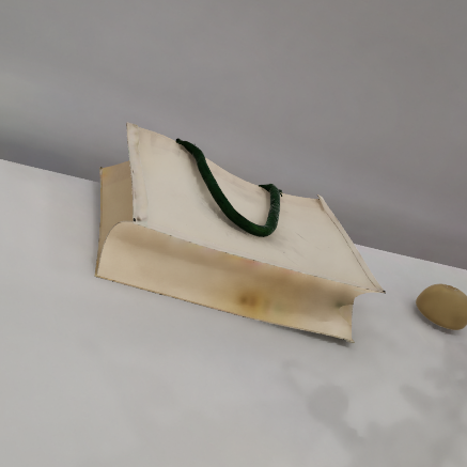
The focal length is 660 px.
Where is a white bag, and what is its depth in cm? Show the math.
Location: (201, 251)
Opposite edges: (100, 196), (369, 270)
Size in pixels = sqrt((369 - 100)**2 + (270 - 196)**2) = 279 px
Actual size ~ 34.4 cm
Depth = focal length * actual size / size in pixels = 660 * 34.4 / 279 = 81.4 cm
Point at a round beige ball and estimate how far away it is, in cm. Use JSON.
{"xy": [458, 307], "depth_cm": 86.7}
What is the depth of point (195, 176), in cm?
84.3
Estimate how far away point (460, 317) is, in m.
0.868
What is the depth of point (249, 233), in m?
0.781
